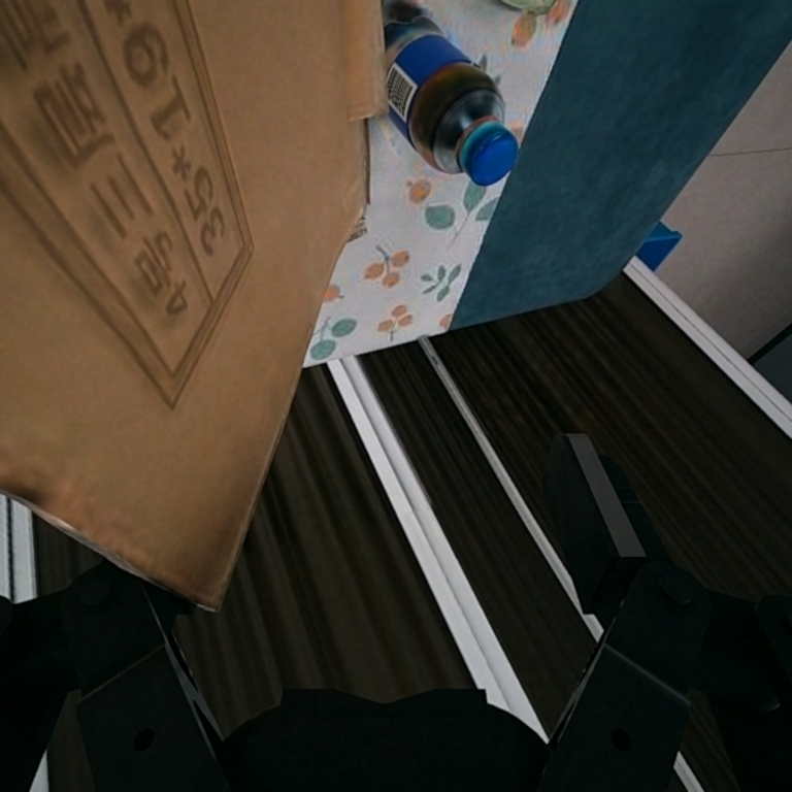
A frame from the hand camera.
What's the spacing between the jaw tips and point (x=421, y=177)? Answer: 0.347 m from the fingertips.
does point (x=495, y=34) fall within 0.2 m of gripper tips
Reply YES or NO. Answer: NO
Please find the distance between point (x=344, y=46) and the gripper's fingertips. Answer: The gap is 0.120 m.
